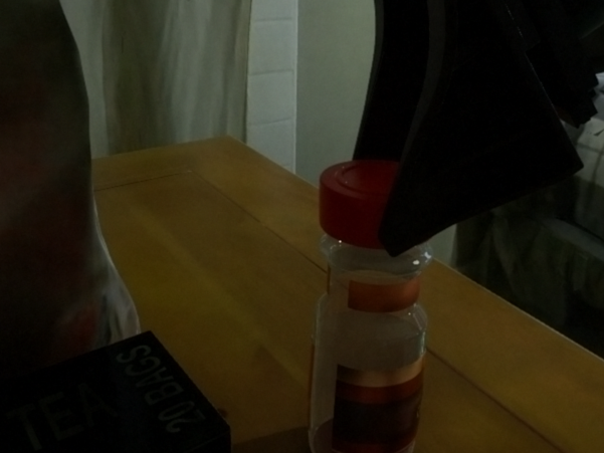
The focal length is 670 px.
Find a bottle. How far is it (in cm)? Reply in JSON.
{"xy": [364, 284], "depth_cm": 27.8}
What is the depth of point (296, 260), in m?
0.494
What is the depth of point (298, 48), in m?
1.493
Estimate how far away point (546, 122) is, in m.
0.237
